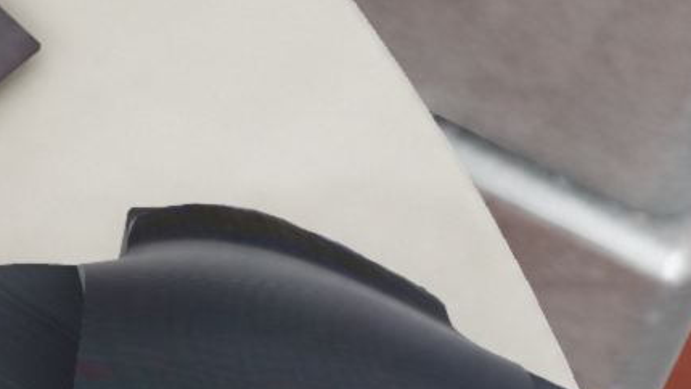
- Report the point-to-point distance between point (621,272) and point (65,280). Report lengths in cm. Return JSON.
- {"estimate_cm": 25.3}
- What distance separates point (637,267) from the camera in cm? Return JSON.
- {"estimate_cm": 79.0}
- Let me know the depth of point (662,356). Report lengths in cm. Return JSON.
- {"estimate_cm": 82.6}
